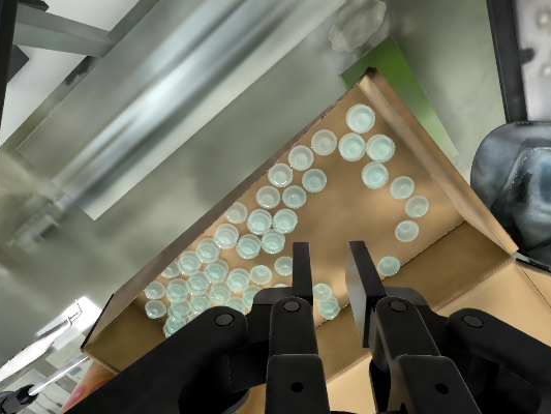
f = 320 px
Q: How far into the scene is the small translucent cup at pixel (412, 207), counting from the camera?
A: approximately 172 mm
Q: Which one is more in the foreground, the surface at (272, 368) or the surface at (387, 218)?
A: the surface at (272, 368)
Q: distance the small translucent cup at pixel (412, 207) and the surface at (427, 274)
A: approximately 38 mm
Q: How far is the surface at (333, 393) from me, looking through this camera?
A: approximately 176 mm
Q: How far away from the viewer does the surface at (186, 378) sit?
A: approximately 72 mm
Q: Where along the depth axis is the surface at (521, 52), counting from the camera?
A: approximately 145 mm
